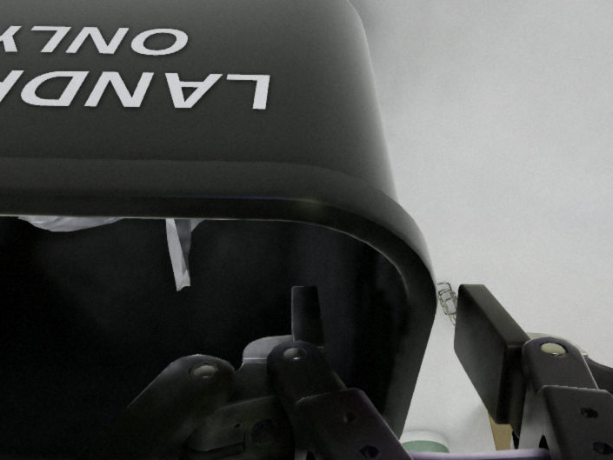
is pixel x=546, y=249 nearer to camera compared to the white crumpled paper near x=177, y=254 Nope
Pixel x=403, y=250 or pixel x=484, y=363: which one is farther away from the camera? Pixel x=484, y=363
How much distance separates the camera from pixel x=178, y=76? 156 millimeters
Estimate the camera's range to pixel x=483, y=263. 365 millimeters
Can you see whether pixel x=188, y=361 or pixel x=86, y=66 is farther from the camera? Pixel x=86, y=66
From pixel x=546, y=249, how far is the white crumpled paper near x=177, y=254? 228 millimeters
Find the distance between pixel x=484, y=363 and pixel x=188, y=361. 74 millimeters
